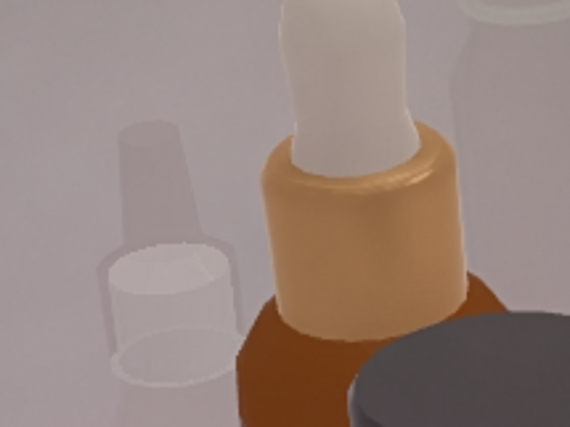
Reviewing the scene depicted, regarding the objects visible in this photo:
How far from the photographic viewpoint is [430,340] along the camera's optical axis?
39.6cm

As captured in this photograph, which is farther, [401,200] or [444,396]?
[401,200]

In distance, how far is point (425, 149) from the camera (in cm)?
41.8

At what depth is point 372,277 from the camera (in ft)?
1.364

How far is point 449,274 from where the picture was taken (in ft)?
1.378

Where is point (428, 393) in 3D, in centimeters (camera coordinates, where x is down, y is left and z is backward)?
(1.5, -1.2, -38.7)

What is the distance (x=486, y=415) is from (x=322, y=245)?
0.038 metres

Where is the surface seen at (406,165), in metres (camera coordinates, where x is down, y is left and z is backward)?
(-0.004, -0.011, -0.416)

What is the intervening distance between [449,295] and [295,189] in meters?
0.018

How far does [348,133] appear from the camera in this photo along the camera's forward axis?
41.4cm

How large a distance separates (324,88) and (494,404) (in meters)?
0.041

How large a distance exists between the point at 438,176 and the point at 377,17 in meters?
0.016

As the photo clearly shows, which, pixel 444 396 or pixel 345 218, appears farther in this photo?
pixel 345 218

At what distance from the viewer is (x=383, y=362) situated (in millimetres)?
394

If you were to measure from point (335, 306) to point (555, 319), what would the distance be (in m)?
0.028

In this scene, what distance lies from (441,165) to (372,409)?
0.125 feet

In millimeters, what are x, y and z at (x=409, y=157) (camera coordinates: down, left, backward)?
(-5, -11, -417)

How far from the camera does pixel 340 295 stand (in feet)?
1.368

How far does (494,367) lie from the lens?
39.0cm

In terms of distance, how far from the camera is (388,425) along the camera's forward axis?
383 mm

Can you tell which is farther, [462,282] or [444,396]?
[462,282]
